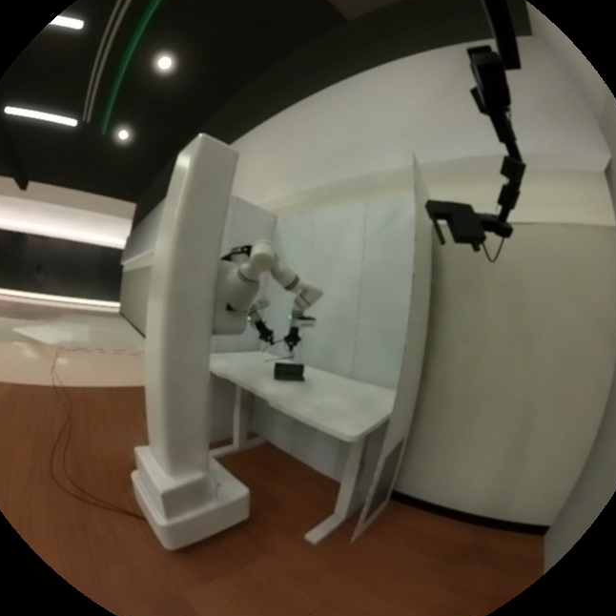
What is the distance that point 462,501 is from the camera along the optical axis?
3.119 ft

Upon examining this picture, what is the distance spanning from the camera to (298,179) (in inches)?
66.77

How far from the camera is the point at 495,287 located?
100.2 centimetres

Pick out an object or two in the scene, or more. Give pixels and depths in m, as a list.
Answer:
- green glasses case (279, 370): 1.344 m

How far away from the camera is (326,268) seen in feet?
5.25

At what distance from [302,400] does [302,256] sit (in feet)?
3.39

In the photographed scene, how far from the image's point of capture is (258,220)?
1842mm

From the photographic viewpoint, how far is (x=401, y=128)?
1175 millimetres

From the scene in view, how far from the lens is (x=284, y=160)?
1.84m

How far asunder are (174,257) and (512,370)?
1.48m

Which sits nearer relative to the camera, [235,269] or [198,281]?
[198,281]

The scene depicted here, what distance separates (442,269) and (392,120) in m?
0.97

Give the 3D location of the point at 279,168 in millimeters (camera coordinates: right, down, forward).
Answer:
(-227, -1144, 1870)

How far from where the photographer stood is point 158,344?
0.73m

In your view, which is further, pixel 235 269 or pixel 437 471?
pixel 437 471

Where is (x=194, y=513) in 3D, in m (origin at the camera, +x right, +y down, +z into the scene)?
(-0.442, 0.827, 0.715)

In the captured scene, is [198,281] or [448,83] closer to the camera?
[198,281]

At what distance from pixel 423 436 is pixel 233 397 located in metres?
1.37
